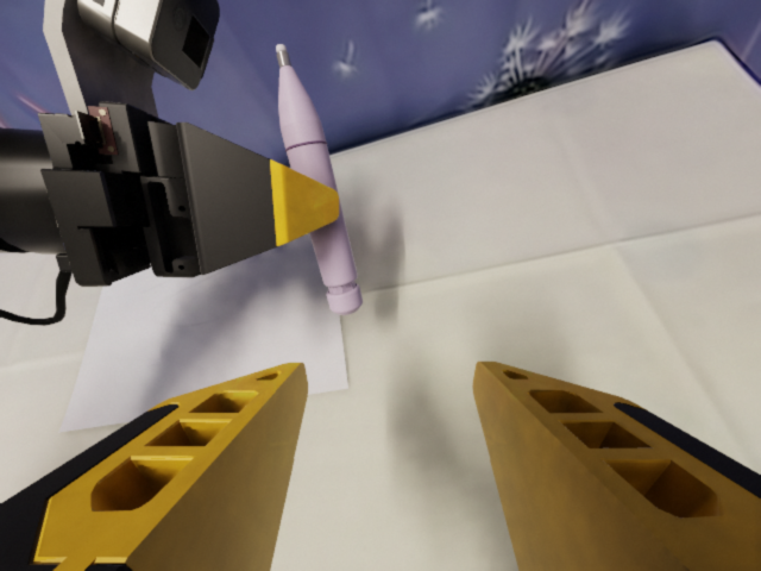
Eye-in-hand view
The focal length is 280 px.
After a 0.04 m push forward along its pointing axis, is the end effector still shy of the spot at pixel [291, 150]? yes
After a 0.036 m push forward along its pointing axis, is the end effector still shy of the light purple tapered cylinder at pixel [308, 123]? yes
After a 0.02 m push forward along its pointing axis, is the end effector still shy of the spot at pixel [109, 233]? yes
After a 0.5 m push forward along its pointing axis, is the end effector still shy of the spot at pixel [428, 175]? no
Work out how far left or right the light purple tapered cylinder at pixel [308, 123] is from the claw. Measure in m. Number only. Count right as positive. -0.039
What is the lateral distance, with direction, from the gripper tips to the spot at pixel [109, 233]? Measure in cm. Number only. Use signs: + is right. -11.3
